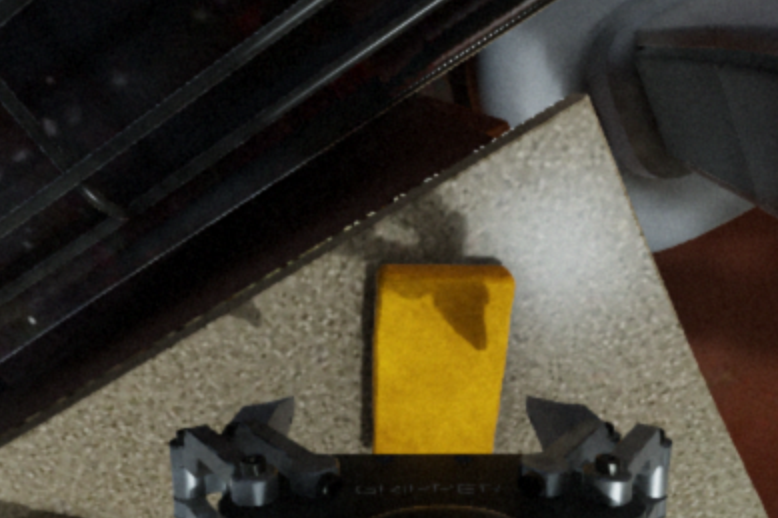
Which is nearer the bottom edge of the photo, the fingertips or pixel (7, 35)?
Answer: The fingertips
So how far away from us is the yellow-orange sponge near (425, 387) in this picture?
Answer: 26.2 centimetres
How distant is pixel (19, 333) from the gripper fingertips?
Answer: 21.5 centimetres
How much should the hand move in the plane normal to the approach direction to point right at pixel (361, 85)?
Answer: Left 2.1 centimetres, up 13.4 centimetres
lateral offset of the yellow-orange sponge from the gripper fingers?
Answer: Right 0.9 centimetres
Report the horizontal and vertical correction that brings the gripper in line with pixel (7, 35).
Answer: Left 18.2 centimetres, up 15.8 centimetres
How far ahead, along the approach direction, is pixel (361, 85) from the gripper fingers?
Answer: 2.7 centimetres
